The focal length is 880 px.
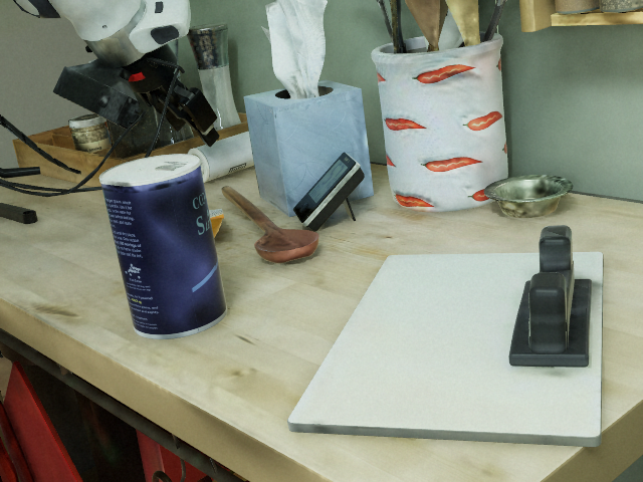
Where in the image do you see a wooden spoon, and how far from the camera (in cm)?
(282,244), 92.6 cm

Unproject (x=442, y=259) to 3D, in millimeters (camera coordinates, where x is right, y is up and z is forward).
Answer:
(113, -17, 822)

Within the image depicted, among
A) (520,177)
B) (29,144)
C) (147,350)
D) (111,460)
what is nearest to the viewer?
(147,350)

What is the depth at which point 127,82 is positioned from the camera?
1055 mm

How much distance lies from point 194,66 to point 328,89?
1.459 ft

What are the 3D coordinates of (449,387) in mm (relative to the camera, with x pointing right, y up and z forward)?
(87, -100, 601)

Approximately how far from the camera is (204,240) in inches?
29.47

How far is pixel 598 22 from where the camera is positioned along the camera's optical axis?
0.828 m

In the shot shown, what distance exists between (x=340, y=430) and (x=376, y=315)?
0.166 metres

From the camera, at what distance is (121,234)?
28.99 inches

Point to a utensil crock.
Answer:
(451,174)

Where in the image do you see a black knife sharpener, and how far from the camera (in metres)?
(552, 298), 0.590 metres

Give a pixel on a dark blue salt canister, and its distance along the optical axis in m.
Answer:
[156, 204], 0.715 m

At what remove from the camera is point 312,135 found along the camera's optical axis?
1016 mm

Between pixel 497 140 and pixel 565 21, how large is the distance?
156mm

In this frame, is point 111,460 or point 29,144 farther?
point 111,460

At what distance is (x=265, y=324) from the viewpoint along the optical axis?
756 millimetres

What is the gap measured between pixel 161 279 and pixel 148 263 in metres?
0.017

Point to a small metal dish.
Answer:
(539, 188)

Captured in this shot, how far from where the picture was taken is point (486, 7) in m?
0.999

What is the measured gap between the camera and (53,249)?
3.412 ft

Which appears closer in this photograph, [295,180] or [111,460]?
[295,180]
